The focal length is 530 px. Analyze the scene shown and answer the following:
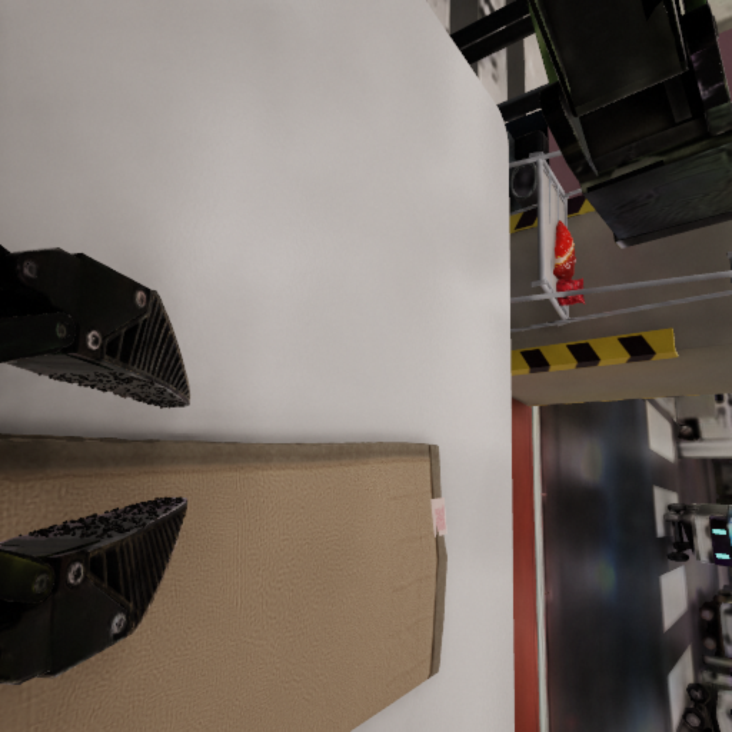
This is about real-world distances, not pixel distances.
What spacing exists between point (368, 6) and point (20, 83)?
0.308 m

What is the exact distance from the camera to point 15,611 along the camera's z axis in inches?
4.17

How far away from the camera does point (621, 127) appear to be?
0.325 ft

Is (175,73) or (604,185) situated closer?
(604,185)

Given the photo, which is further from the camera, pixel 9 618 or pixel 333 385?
pixel 333 385

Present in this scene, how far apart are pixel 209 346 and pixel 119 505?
0.088 meters

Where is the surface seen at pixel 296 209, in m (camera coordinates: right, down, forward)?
(-0.043, -0.097, 0.329)

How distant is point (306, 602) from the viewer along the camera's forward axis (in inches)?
11.14

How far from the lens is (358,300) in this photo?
1.216 feet

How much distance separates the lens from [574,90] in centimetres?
9.0

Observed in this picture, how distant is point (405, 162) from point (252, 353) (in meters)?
0.244

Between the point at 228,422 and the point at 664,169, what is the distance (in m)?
0.222

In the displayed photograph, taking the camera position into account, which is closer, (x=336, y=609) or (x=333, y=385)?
(x=336, y=609)

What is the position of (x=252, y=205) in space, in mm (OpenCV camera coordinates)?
(-64, -90, 300)

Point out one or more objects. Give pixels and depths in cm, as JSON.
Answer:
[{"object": "snack bag", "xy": [562, 265], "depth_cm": 192.7}, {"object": "rack", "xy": [548, 238], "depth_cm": 192.9}]

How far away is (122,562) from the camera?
0.141 meters

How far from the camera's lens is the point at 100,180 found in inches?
9.05

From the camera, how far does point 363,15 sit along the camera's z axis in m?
0.416
